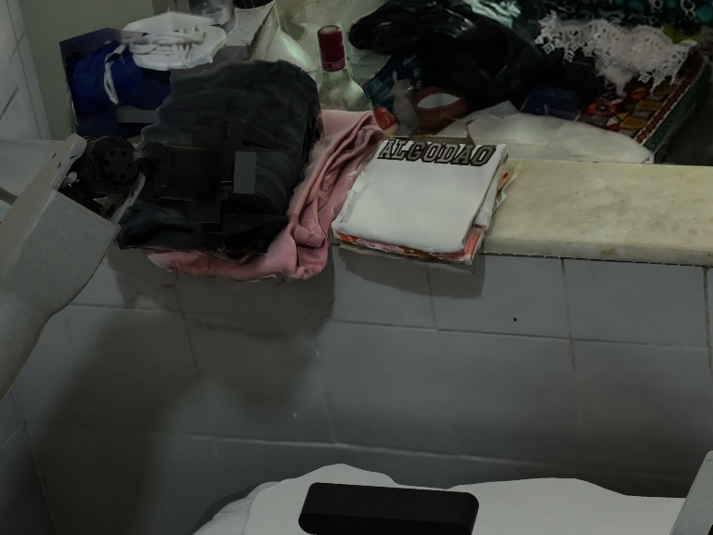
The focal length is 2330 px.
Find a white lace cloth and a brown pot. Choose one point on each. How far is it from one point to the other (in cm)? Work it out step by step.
White lace cloth: at (664, 52), depth ≈ 365.7 cm
Brown pot: at (450, 102), depth ≈ 370.2 cm
Difference across the image ≈ 34.1 cm
Depth difference = 370.2 - 365.7 = 4.5 cm
Straight-line distance = √(difference across the image² + depth difference²) = √(34.1² + 4.5²) = 34.4 cm
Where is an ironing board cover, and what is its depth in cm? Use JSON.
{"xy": [239, 503], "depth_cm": 292.9}
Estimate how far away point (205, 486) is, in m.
3.173
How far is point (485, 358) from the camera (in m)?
2.887
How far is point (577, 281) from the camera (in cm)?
276.9
